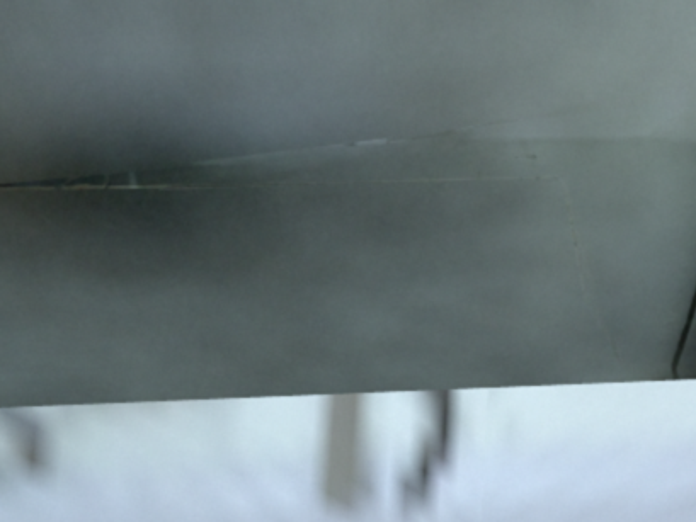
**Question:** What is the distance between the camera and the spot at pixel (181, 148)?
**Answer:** Approximately 1.33 meters

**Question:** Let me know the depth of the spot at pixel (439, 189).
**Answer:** Approximately 1.36 meters

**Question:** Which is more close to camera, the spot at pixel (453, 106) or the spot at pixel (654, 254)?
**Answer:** The spot at pixel (453, 106)

